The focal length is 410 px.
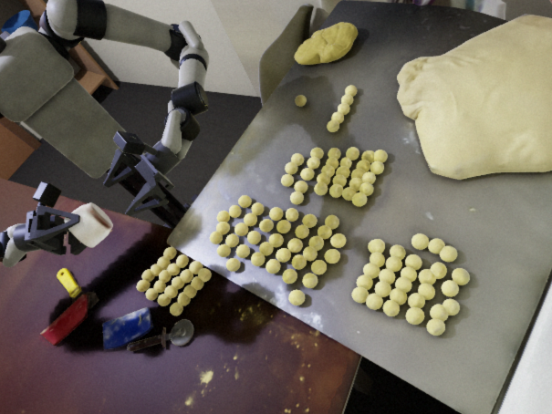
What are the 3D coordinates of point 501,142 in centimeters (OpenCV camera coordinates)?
(47.4, -13.5, 86.8)

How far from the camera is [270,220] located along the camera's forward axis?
3.271ft

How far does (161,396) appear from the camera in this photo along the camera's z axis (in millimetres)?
881

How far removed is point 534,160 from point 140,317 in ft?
3.10

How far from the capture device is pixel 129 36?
97.9cm

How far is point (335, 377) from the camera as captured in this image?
78.9 cm

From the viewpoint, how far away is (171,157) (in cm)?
80.4

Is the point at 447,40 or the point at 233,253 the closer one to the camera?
the point at 233,253

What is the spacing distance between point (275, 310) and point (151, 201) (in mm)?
351

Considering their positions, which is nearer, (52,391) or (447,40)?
(52,391)

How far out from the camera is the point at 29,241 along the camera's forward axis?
754 mm

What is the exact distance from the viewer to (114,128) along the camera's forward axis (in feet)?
3.90

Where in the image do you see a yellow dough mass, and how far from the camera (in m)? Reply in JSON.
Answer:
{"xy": [331, 43], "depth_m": 1.213}

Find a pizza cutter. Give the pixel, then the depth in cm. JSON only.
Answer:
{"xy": [182, 337], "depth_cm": 93.0}

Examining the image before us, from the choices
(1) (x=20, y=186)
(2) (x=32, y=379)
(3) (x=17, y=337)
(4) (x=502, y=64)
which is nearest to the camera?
(4) (x=502, y=64)

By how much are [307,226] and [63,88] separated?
0.71 m

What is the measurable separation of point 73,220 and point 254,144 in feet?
1.81

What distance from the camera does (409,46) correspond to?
3.810 feet

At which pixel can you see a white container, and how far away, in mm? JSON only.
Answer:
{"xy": [91, 232], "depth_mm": 771}

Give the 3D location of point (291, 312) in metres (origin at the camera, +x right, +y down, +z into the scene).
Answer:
(0.033, 0.227, 0.880)
